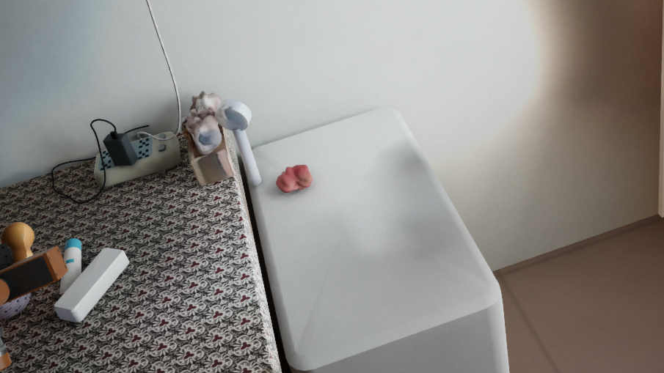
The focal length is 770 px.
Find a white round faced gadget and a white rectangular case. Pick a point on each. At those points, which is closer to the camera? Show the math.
White round faced gadget: at (238, 117), depth ≈ 149.9 cm
White rectangular case: at (91, 281), depth ≈ 128.3 cm
Depths: 128.3 < 149.9
Closer to the camera: white rectangular case
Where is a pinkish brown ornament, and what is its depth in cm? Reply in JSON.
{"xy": [202, 108], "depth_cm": 154.5}
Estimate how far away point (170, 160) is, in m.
1.557
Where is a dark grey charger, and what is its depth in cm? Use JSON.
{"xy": [117, 152], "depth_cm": 152.5}
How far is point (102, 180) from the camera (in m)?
1.545
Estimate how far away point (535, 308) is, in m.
2.034
